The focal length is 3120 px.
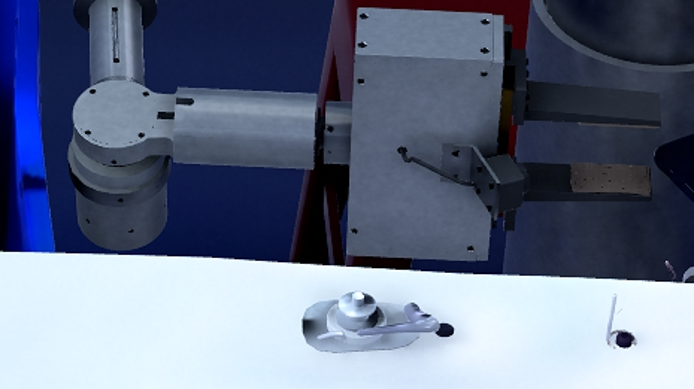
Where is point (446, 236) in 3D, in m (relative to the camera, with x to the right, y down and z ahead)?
(0.058, 0.024, 1.806)

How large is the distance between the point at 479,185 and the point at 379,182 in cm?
6.0

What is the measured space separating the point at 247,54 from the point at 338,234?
55.8cm

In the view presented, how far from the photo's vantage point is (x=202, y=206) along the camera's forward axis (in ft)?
10.433

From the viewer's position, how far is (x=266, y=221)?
3.166 m

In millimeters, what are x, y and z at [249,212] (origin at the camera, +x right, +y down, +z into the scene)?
(-99, 18, 3176)

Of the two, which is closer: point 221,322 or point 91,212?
point 221,322

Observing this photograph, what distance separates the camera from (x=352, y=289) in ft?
5.183

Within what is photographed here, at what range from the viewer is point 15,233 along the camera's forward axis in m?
2.578

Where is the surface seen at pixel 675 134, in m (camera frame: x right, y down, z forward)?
(0.211, -0.038, 2.004)

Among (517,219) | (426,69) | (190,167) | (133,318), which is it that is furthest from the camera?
(190,167)

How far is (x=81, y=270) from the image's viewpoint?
5.190ft

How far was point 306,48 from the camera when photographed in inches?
133.67

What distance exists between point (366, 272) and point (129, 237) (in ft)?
0.910

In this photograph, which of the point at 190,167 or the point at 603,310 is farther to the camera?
the point at 190,167

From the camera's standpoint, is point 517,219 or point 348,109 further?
point 517,219

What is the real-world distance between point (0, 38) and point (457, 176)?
0.937 meters

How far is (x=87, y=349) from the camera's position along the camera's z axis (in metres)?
1.536

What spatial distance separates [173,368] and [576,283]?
0.706 feet

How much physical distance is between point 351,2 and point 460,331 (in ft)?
3.825

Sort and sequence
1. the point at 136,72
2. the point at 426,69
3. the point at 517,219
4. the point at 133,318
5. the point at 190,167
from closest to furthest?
1. the point at 133,318
2. the point at 426,69
3. the point at 136,72
4. the point at 517,219
5. the point at 190,167

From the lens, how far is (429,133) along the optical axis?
69.21 inches

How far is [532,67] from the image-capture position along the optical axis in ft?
6.692
